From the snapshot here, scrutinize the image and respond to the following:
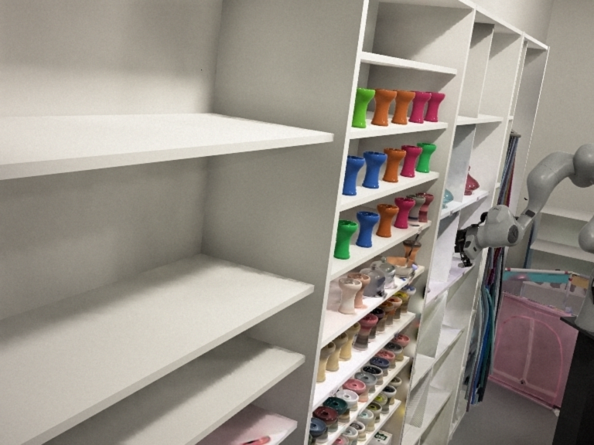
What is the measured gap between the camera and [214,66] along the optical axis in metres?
1.368

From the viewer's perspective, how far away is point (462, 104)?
2414 millimetres

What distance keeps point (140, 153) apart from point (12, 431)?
343 millimetres

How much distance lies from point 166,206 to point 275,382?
40.4 cm

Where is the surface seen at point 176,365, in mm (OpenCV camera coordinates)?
(-173, 206, 958)

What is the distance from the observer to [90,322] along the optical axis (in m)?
1.044

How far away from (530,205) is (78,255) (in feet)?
6.429

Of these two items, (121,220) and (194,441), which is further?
(121,220)

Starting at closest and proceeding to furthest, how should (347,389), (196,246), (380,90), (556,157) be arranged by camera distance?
(196,246)
(380,90)
(347,389)
(556,157)

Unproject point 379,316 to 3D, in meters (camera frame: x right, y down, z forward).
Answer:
(0.230, 0.262, 1.863)

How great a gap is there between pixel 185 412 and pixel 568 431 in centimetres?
198.8

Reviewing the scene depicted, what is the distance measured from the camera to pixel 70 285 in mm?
1133

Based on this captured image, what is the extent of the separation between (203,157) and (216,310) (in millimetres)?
383

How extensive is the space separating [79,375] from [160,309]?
26.5cm

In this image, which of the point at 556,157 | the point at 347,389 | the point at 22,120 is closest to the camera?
the point at 22,120

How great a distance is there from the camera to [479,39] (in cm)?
235.3

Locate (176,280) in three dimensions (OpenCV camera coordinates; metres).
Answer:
(-0.231, 0.111, 1.282)

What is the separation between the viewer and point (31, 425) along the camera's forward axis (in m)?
0.754

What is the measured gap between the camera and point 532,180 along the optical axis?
2.562 metres

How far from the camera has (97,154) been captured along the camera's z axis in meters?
0.736

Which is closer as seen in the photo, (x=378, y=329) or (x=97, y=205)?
(x=97, y=205)

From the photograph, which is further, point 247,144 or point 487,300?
point 487,300

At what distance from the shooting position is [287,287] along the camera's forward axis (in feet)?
4.315
